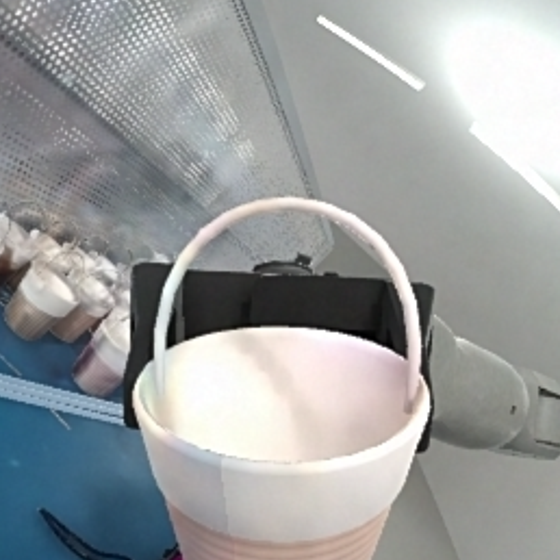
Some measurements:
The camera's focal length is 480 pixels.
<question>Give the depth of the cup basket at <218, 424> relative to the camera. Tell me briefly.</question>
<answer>About 151 millimeters.</answer>
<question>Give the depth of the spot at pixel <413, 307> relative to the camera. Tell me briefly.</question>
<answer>About 113 millimeters.</answer>
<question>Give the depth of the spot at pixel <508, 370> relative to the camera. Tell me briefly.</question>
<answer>About 448 millimeters.</answer>
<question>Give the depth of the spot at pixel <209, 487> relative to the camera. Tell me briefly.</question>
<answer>About 90 millimeters.</answer>
